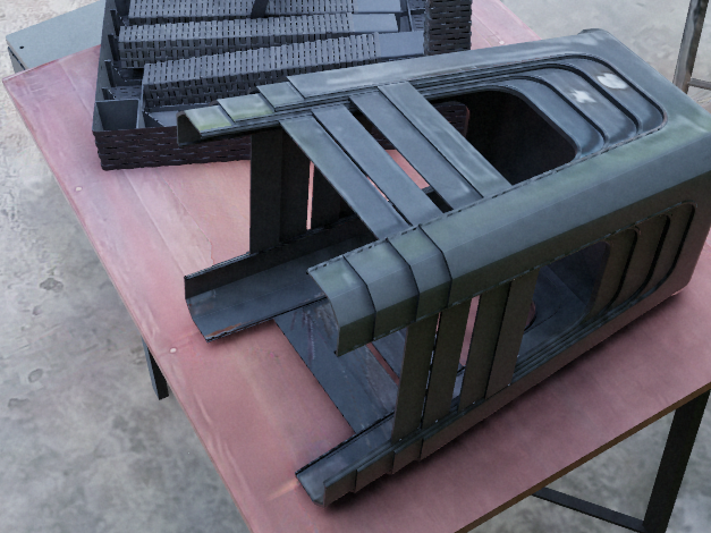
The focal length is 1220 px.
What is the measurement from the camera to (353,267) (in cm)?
118.3

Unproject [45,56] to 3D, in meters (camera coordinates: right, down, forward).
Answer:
(-0.642, -0.436, 2.521)

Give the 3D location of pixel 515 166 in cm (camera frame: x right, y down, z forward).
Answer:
(21.5, -13.5, 164.0)

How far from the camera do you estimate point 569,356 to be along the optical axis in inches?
59.13

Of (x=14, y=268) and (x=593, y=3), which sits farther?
(x=593, y=3)

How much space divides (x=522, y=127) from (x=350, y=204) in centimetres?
41.8

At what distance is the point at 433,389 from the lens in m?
1.35

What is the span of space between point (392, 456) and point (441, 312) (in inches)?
8.84

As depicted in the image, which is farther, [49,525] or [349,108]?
[49,525]

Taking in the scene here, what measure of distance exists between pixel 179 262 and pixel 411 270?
1.869 feet

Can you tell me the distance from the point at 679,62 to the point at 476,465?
1.69 meters

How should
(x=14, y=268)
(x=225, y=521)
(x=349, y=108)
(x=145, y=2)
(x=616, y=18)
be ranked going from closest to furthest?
(x=349, y=108) → (x=145, y=2) → (x=225, y=521) → (x=14, y=268) → (x=616, y=18)

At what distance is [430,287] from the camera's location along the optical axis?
1196mm

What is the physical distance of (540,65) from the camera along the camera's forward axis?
1490 millimetres

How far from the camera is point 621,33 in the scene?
3.19 metres

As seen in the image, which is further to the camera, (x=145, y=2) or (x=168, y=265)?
(x=145, y=2)

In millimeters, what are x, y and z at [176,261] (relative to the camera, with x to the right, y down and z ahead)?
(-247, -7, 1678)

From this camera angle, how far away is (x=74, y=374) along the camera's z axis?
2.49 meters

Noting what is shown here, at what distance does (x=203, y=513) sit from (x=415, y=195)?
117.0 centimetres

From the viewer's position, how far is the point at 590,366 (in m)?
1.53

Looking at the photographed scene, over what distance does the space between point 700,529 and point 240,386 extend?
3.524 feet

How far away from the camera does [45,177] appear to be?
9.423 feet

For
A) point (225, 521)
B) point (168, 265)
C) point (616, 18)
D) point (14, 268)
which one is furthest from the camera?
point (616, 18)
